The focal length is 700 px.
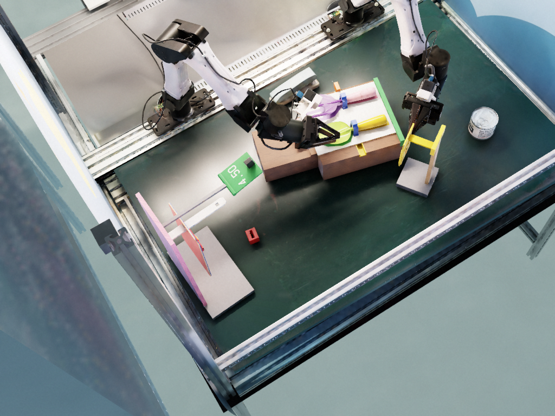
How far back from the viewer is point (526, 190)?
6.190 ft

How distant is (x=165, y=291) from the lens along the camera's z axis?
104.0 cm

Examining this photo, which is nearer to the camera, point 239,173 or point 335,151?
point 239,173

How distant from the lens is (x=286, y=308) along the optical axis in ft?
5.883

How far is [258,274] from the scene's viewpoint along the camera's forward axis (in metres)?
1.841

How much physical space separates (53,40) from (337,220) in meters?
1.115

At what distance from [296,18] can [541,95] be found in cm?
78.4

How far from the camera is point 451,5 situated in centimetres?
223.8

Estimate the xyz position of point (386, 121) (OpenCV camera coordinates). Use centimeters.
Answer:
(29.5, -23.5, 189.1)

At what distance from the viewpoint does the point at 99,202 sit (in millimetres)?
1403

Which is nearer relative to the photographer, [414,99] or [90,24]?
[414,99]

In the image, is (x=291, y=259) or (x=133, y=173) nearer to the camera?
(x=291, y=259)

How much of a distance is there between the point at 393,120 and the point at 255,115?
0.402 metres

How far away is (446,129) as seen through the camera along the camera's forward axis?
6.527 ft

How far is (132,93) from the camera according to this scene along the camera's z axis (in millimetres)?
2131

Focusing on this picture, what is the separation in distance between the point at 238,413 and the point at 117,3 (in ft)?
4.494

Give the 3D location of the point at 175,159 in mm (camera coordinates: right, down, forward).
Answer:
(-296, -141, 2017)
